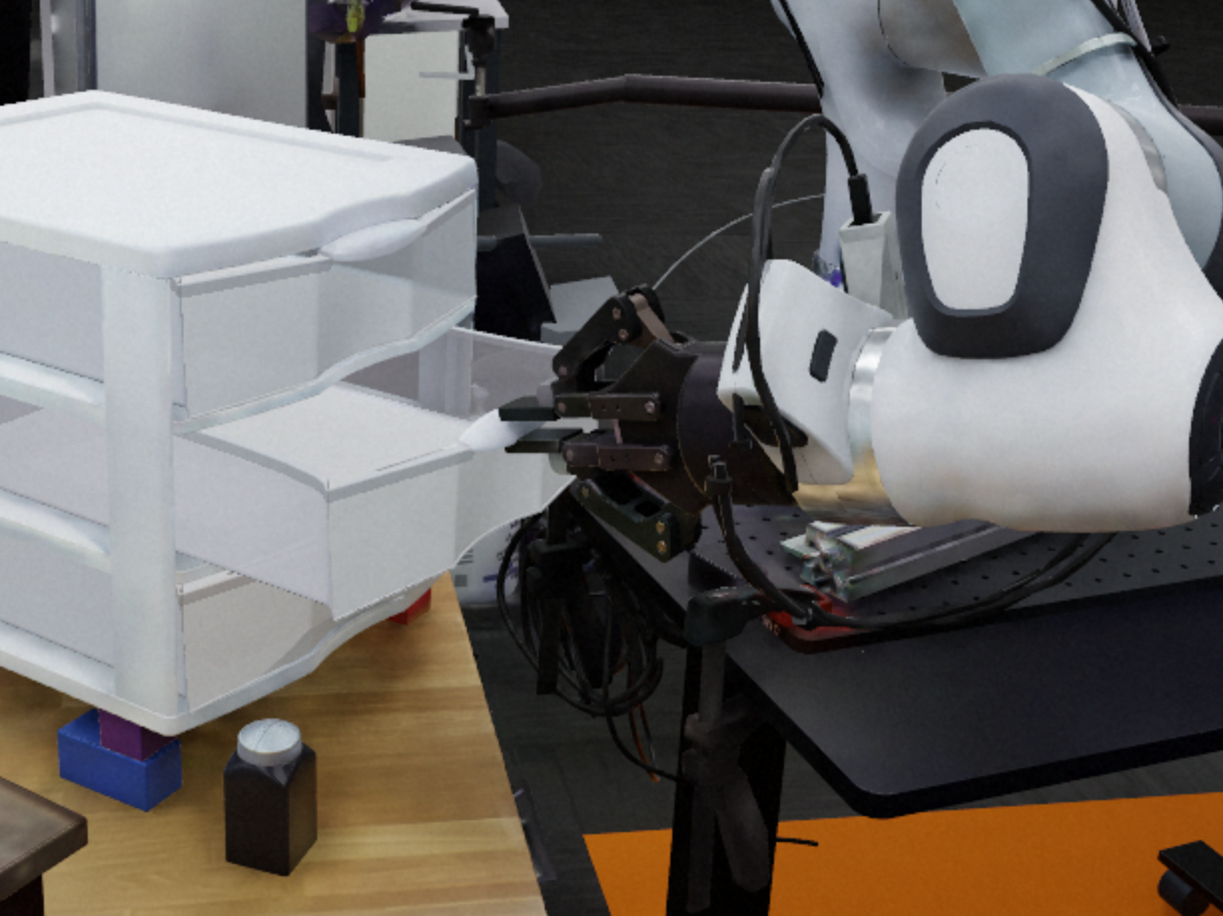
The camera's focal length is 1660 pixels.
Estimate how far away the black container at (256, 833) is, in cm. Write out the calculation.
True size ≈ 7.6 cm
Edges: (270, 718), (270, 874)
Size in the image = 874 - 718 = 156 px
Depth = focal length × true size / size in the image = 1660 × 7.6 / 156 = 80.9 cm
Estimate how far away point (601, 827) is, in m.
2.08
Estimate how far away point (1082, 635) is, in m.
1.09
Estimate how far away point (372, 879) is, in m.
0.82
